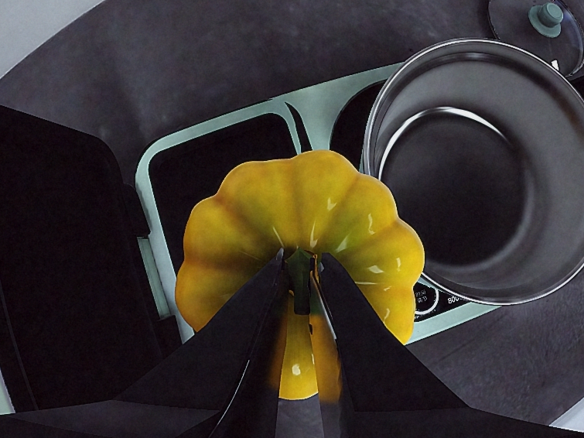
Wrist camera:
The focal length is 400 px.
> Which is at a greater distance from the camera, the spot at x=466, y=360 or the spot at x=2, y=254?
The spot at x=466, y=360
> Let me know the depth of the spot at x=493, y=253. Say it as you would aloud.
Twenty-eight centimetres
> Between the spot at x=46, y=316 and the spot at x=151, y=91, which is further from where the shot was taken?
The spot at x=151, y=91
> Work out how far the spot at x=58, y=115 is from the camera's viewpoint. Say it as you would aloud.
Forty-four centimetres
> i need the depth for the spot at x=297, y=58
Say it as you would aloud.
Forty-three centimetres
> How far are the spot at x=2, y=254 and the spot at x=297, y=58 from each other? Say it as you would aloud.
Thirty-six centimetres
